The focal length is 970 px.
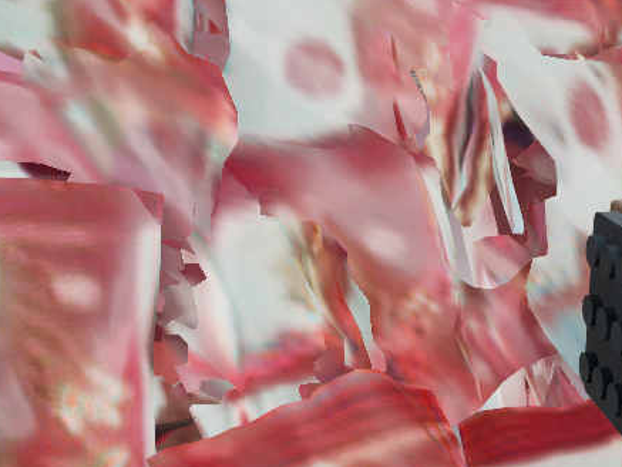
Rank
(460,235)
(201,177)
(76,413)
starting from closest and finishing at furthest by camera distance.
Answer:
1. (76,413)
2. (201,177)
3. (460,235)

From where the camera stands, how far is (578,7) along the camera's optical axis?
0.613 feet

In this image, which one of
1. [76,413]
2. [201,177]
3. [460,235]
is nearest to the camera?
[76,413]

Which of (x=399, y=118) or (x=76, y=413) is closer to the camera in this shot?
(x=76, y=413)

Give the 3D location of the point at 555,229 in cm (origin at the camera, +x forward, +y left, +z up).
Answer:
(15.8, -4.0, 0.1)

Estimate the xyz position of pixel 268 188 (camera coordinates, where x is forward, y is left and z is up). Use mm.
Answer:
(162, 7, 7)

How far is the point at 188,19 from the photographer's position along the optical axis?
0.559 ft

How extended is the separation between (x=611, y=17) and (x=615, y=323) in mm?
117

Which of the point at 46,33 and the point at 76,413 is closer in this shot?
the point at 76,413

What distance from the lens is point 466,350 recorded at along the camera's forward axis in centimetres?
15.0

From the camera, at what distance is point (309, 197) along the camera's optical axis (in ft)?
0.527

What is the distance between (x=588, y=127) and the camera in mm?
164

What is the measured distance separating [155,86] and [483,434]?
0.251 ft

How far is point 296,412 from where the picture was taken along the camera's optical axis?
5.60 inches

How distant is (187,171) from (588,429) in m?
0.074

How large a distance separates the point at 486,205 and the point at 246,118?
10.1 centimetres

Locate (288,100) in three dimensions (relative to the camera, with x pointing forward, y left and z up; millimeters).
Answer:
(164, 4, 22)

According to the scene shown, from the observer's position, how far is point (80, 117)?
0.156 meters

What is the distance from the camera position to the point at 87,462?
0.134m

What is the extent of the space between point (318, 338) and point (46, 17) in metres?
0.069

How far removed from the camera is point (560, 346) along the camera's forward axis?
0.150 m
